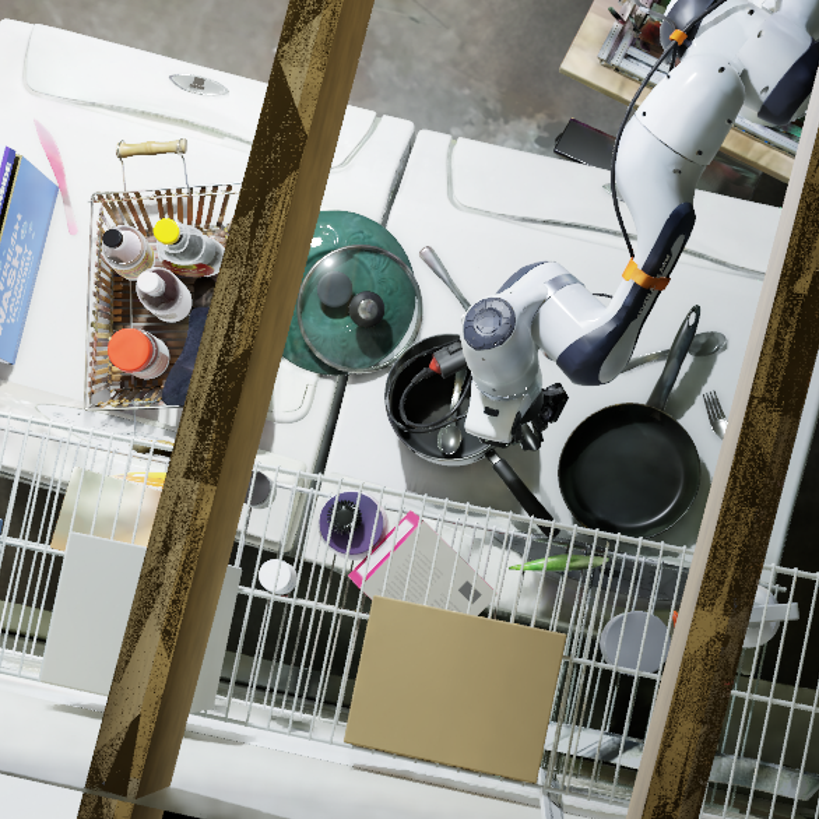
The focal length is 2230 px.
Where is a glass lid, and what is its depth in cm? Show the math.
Location: (350, 313)
Edges: (314, 353), (405, 262)
Size in the image = sqrt((405 - 314)**2 + (353 - 262)**2) = 129 px
Actual size ~ 19.0 cm
Depth = focal length * actual size / size in the image = 2230 * 19.0 / 129 = 328.4 cm
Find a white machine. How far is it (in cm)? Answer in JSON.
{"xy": [158, 77], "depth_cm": 344.6}
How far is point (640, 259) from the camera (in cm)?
274.1
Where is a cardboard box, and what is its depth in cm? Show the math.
Location: (426, 663)
Edges: (358, 669), (551, 709)
Size in the image = sqrt((551 - 358)**2 + (709 - 669)**2) = 197 px
Actual size ~ 22.0 cm
Depth = focal length * actual size / size in the image = 2230 * 22.0 / 197 = 249.0 cm
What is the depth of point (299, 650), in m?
4.238
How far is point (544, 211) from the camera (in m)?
3.335
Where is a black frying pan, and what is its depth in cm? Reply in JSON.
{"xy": [631, 477], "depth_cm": 327.0}
